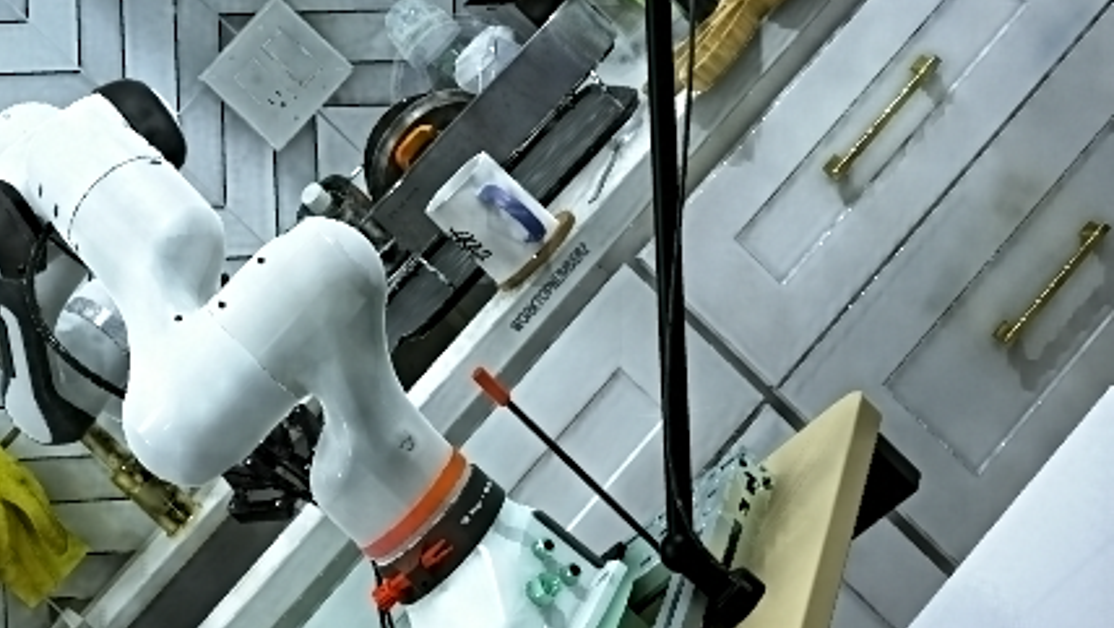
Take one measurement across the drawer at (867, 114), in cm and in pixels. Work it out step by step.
Actual size: about 18.0 cm
Edge pixels: (808, 62), (950, 186)
Size in the image = sqrt((950 - 808)^2 + (186 - 62)^2) = 189 px
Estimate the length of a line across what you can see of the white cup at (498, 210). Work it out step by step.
Actual size: about 7.9 cm
Edge pixels: (462, 250), (520, 187)
Size in the image = sqrt((520 - 462)^2 + (250 - 187)^2) = 86 px
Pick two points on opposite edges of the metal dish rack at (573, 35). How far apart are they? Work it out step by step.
Actual size: about 29.7 cm
Edge pixels: (385, 226), (590, 5)
Size in the image = sqrt((590 - 385)^2 + (226 - 5)^2) = 301 px
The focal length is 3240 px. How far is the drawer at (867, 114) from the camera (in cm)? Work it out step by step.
Distance from the camera = focal length * actual size / size in the image = 3240 * 18.0 / 189 = 308.6 cm
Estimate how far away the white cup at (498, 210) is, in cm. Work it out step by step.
Distance from the camera = focal length * actual size / size in the image = 3240 * 7.9 / 86 = 297.6 cm
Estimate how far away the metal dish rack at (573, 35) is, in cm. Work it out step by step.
Distance from the camera = focal length * actual size / size in the image = 3240 * 29.7 / 301 = 319.7 cm
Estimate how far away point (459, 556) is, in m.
2.577
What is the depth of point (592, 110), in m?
3.356
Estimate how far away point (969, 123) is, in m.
3.082
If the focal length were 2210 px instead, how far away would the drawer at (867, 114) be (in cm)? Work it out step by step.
Distance from the camera = focal length * actual size / size in the image = 2210 * 18.0 / 189 = 210.5 cm
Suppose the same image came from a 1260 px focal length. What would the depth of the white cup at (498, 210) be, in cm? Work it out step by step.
Distance from the camera = focal length * actual size / size in the image = 1260 * 7.9 / 86 = 115.7 cm
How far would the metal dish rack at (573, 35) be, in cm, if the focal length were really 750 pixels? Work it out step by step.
Distance from the camera = focal length * actual size / size in the image = 750 * 29.7 / 301 = 74.0 cm
